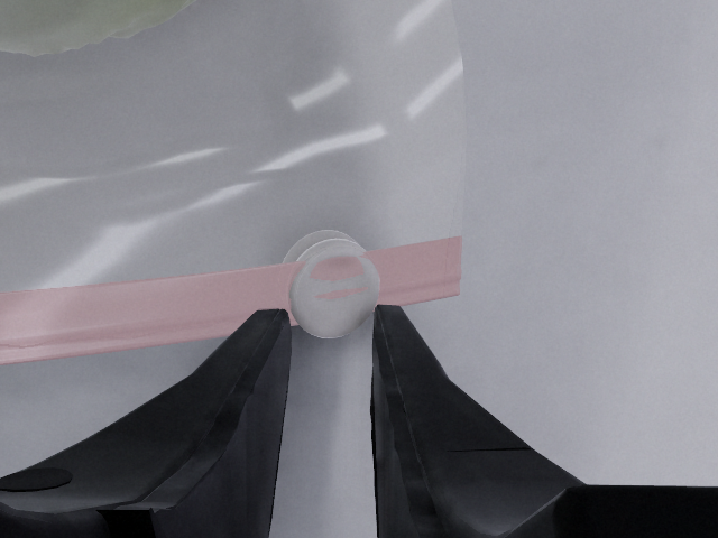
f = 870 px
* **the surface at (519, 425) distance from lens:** 19.7 cm
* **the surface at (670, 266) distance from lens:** 20.2 cm
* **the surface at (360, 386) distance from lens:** 18.5 cm
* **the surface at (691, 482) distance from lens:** 21.3 cm
